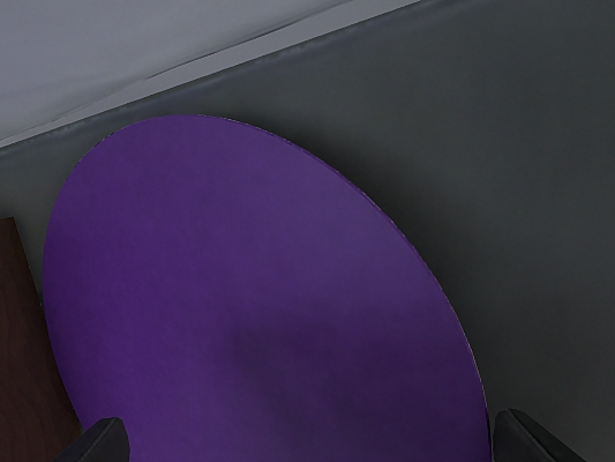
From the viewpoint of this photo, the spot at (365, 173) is 5 in away.
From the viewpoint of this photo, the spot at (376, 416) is 4 in away.
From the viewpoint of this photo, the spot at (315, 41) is 5 in away.
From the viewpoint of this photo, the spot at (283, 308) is 5 in away.
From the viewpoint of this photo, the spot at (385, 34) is 5 in away.
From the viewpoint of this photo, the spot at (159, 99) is 6 in away.
